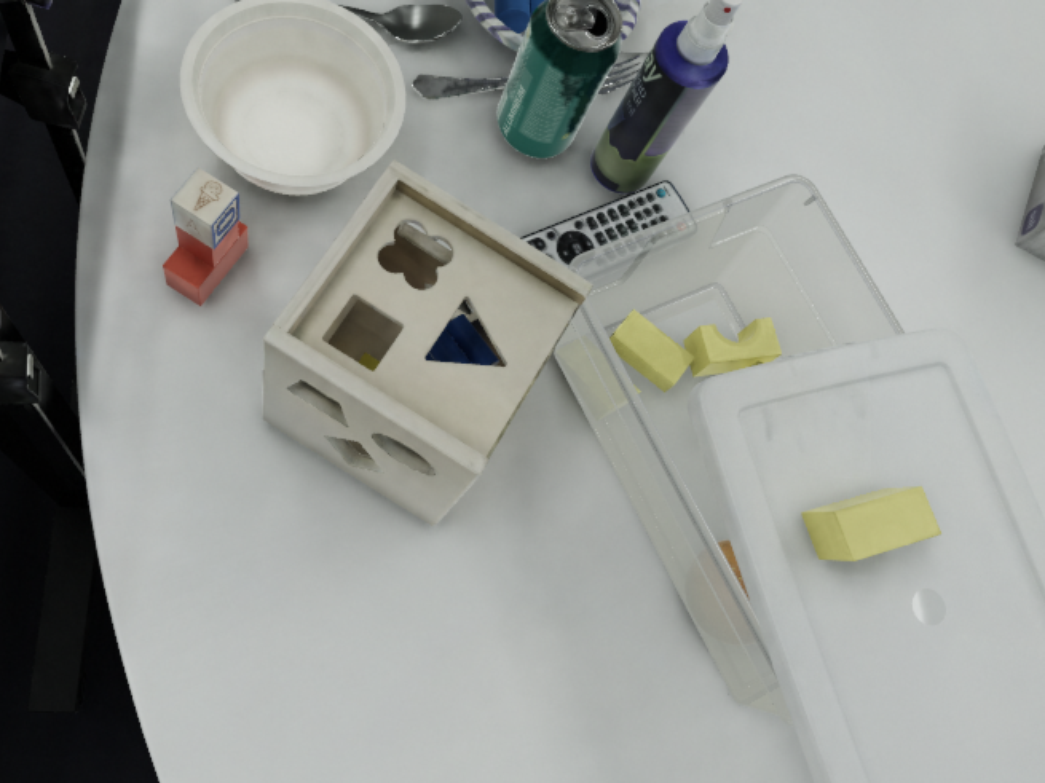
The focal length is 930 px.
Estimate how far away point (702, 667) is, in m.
0.647
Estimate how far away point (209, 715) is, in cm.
58.2
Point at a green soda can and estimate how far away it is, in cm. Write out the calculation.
Pixel: (581, 50)
Edges: (515, 57), (599, 88)
Size in pixels = √((599 - 515)² + (88 - 57)²) = 90 px
Real size ≈ 6.5 cm
Depth = focal length × real size / size in pixels = 930 × 6.5 / 90 = 67.2 cm
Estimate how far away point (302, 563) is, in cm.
61.7
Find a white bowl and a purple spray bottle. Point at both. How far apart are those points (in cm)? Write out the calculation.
White bowl: at (329, 88), depth ≈ 70.8 cm
Purple spray bottle: at (664, 78), depth ≈ 61.7 cm
Difference across the image ≈ 23.5 cm
Depth difference = 70.8 - 61.7 = 9.1 cm
Distance = √(difference across the image² + depth difference²) = √(23.5² + 9.1²) = 25.2 cm
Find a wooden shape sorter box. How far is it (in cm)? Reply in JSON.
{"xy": [393, 289], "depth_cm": 53.8}
